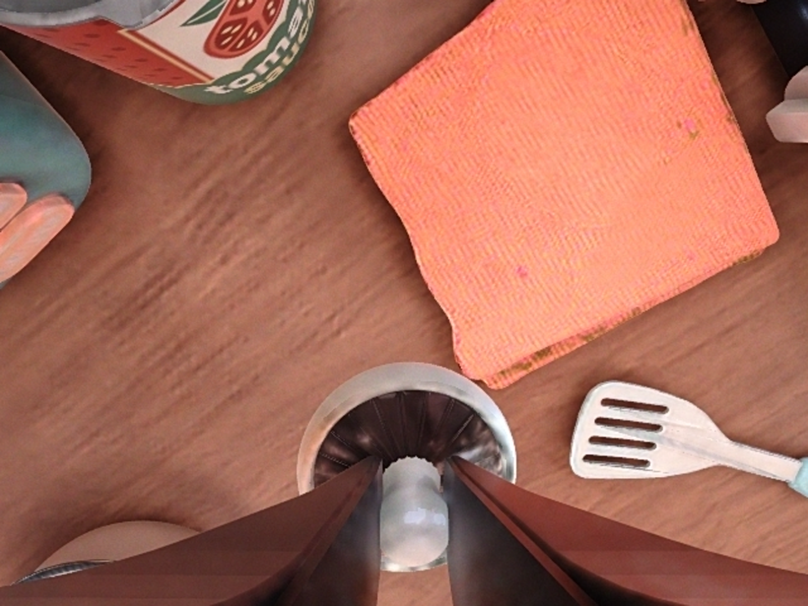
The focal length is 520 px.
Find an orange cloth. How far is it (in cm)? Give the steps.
Location: (576, 212)
Edges: (409, 235), (722, 90)
Size in pixels = sqrt((722 - 409)^2 + (235 - 90)^2) = 345 px
Physical size: about 10.1 cm
Distance from the camera = focal length * physical size / size in pixels = 520 * 10.1 / 345 = 15.2 cm
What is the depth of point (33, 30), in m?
0.086
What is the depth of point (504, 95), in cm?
15.2
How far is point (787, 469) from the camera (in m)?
0.182
